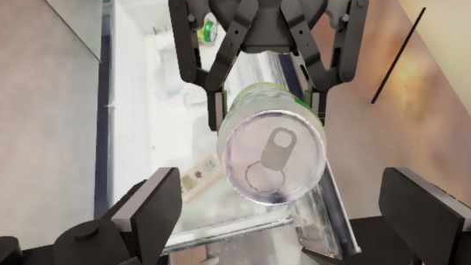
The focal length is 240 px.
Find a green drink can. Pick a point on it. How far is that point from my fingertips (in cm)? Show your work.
Where the fingertips would meet: pixel (279, 181), depth ≈ 10.7 cm
Green drink can: pixel (276, 129), depth ≈ 12.3 cm
Ahead = object depth - fingertip depth = 12.3 - 10.7 = 1.6 cm
Right of the fingertips ≈ 0.0 cm
Down from the fingertips ≈ -2.3 cm
Straight-line distance = √(ahead² + right² + down²) = √(1.6² + 0.0² + (-2.3)²) = 2.8 cm
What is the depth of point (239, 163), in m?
0.13
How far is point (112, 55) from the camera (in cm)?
57.9
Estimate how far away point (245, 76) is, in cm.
65.3
